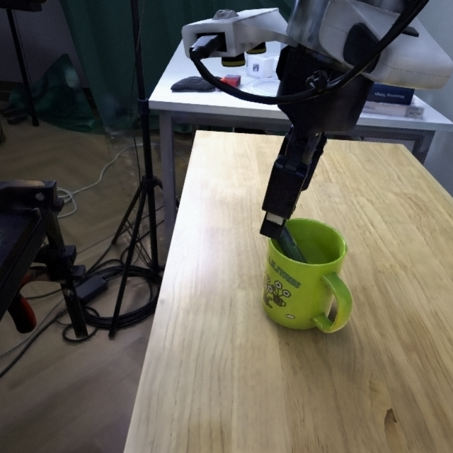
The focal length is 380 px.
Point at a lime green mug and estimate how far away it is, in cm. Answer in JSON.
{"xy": [293, 299], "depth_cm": 40.5}
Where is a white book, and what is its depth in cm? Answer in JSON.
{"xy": [395, 110], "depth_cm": 101.2}
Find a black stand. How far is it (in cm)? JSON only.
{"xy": [155, 269], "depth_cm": 139.7}
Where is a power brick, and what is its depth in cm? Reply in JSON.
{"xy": [98, 288], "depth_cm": 132.4}
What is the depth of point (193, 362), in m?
0.385
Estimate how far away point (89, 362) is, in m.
1.126
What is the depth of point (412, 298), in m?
0.493
